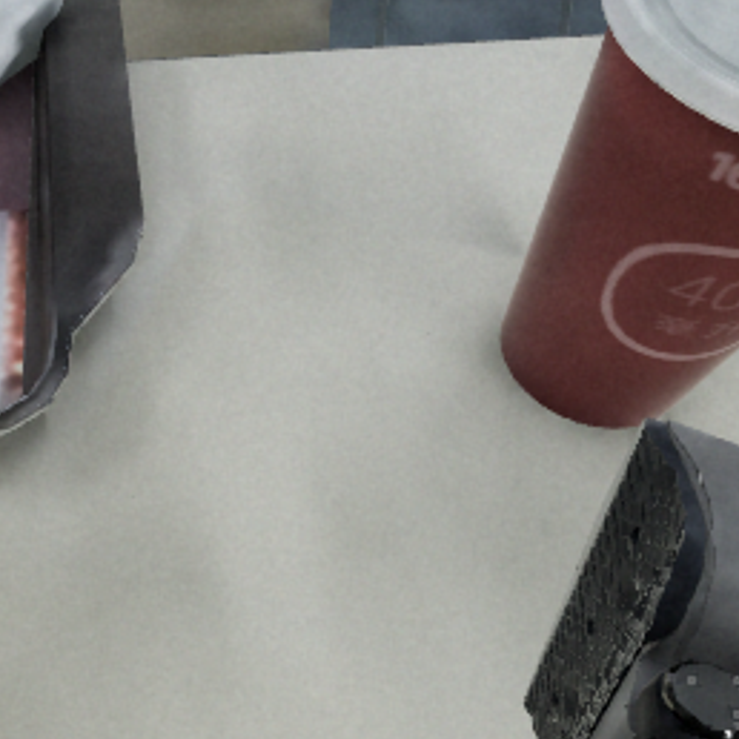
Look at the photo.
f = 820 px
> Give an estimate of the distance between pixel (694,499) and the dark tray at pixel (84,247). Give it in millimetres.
223 millimetres.
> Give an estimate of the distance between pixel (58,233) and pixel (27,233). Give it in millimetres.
26 millimetres.
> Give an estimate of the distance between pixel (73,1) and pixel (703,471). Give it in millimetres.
337 millimetres.
